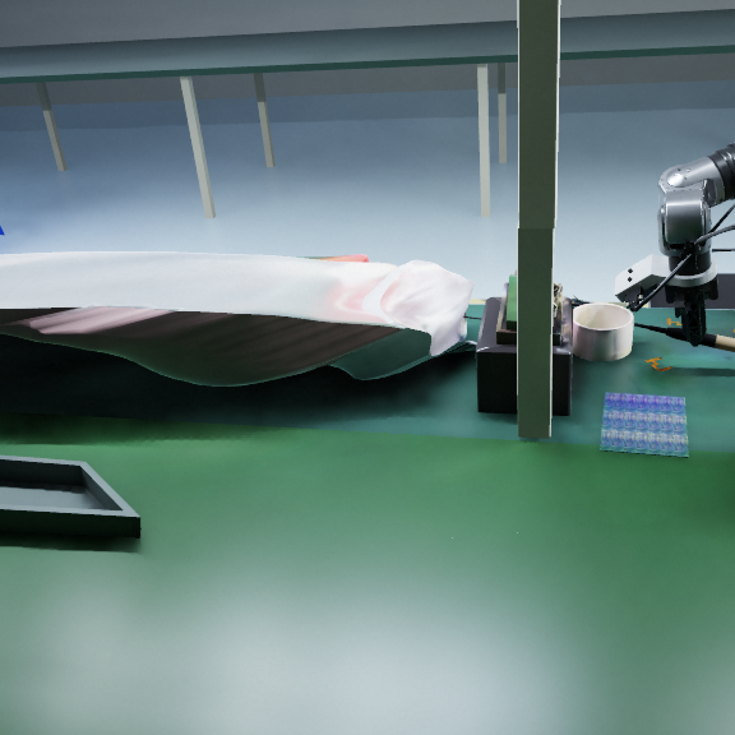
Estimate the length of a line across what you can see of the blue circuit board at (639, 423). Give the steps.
Actual span ≈ 9.7 cm
Edge pixels: (602, 421), (686, 427)
Apparent span = √((686 − 602)² + (427 − 421)²) = 84 px
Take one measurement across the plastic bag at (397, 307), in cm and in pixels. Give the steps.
Actual span ≈ 12.9 cm
Edge pixels: (387, 275), (414, 364)
Apparent span = √((414 − 387)² + (364 − 275)²) = 93 px
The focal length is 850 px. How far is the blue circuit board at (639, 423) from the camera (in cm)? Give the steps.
Distance = focal length × actual span ÷ apparent span = 850 × 9.7 ÷ 84 = 98.2 cm
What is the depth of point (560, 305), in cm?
107.6
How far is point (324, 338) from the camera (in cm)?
105.0
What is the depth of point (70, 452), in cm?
105.4
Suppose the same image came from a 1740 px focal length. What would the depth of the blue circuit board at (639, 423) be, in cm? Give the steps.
Distance = focal length × actual span ÷ apparent span = 1740 × 9.7 ÷ 84 = 200.9 cm
